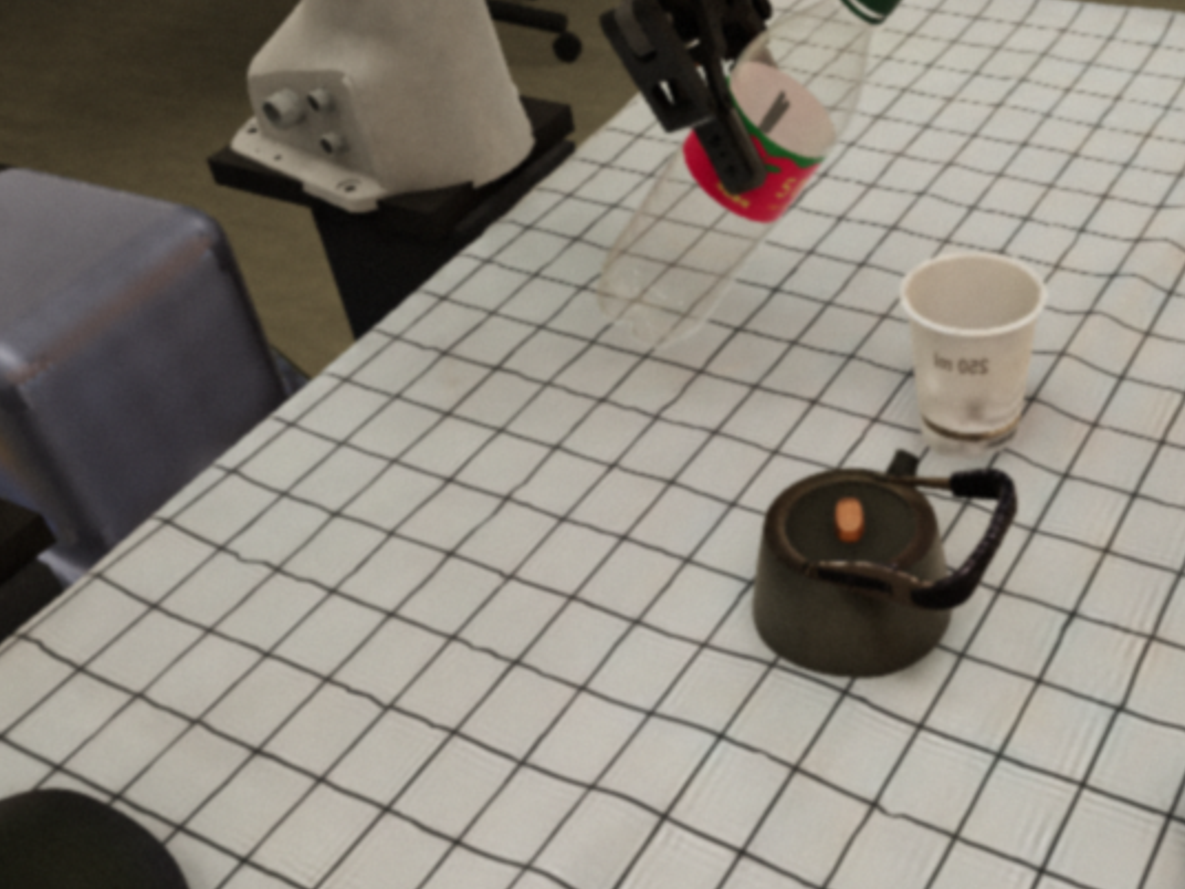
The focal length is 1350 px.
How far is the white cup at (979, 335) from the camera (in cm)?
70.5
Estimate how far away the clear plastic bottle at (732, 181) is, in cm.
69.5
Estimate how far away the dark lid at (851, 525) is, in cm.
61.8
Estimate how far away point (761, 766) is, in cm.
58.8
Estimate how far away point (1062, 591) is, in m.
0.659
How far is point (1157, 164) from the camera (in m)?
0.941
